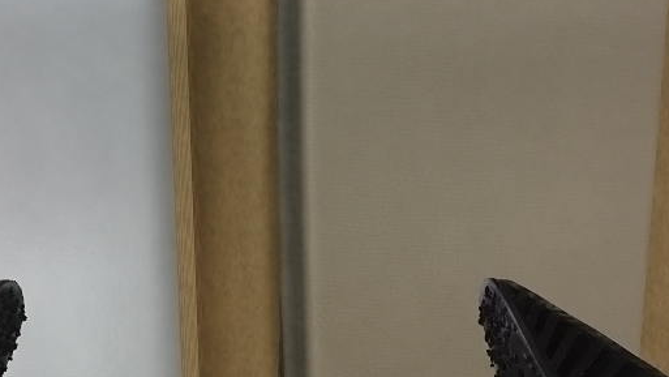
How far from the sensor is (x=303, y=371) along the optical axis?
249mm

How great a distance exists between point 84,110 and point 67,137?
0.051ft

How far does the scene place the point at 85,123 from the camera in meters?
0.247

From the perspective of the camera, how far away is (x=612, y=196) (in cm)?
24.8

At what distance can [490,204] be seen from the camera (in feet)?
0.788

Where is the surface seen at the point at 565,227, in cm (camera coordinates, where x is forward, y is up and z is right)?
(24.6, -1.7, 10.2)

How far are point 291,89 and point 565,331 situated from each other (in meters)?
0.162

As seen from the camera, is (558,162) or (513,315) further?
(558,162)

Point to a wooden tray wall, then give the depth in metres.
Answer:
(183, 174), 0.228 metres

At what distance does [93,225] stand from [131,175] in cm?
3.1

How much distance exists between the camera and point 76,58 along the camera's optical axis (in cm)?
24.2

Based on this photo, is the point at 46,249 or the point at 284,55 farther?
the point at 46,249

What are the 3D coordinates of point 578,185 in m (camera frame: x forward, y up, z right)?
(0.245, 0.001, 0.107)

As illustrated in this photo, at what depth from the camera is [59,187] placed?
0.823ft

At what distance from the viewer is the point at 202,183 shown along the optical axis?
24.6 cm

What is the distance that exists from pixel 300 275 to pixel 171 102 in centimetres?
9.4

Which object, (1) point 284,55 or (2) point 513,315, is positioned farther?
(1) point 284,55

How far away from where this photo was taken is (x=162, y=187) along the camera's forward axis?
25.3cm
